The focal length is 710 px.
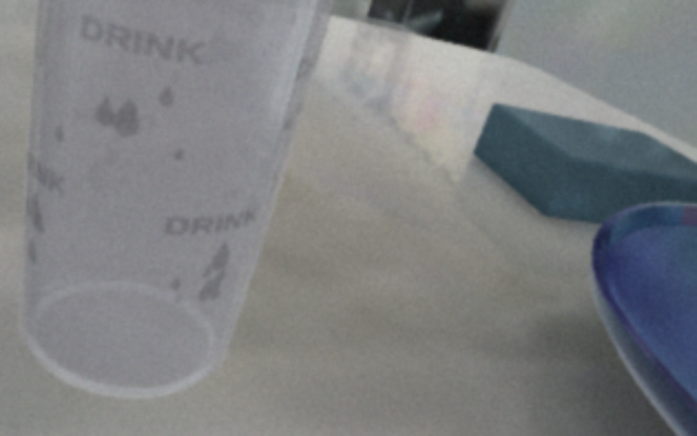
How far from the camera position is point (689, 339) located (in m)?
0.290

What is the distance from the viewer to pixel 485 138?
1.655 feet

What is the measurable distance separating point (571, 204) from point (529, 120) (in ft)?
0.230

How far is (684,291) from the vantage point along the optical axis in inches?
12.72

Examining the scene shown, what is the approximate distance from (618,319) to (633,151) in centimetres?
28.4

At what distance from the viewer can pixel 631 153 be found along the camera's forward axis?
1.570 ft

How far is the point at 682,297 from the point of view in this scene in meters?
0.319

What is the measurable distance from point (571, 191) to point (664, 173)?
64 millimetres

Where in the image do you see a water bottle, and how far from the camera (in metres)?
(211,34), 0.147 metres

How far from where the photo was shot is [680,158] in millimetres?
509

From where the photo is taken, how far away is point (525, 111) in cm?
50.3

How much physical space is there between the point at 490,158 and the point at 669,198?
0.111m

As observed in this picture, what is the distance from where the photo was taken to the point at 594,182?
1.438ft

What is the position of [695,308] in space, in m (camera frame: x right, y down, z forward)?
(0.147, 0.039, 0.314)

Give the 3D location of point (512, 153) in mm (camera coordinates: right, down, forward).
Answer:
(106, -40, 475)
